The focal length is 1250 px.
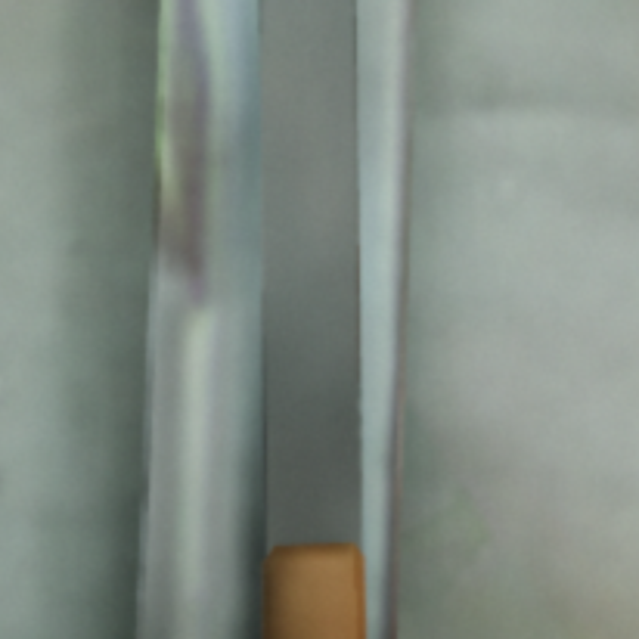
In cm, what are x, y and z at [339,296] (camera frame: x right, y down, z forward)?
(0.2, -0.3, 14.9)

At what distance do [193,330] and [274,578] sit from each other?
0.102 feet

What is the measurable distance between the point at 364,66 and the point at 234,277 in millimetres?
31

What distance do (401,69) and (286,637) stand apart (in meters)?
0.07

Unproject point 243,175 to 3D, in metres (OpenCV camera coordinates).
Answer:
(-0.009, -0.018, 0.153)

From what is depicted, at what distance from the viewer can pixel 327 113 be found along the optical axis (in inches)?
5.86

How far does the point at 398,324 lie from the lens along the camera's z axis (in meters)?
0.15

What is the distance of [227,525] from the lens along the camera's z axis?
154 mm

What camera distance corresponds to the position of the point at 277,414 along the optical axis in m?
0.15

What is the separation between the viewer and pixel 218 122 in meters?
0.15

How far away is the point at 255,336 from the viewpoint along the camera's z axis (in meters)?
0.15

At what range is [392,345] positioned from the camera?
0.507 feet

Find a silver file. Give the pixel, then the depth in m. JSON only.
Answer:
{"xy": [305, 333], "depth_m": 0.148}

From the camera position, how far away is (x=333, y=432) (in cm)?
14.8

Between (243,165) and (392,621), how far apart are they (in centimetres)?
5.9
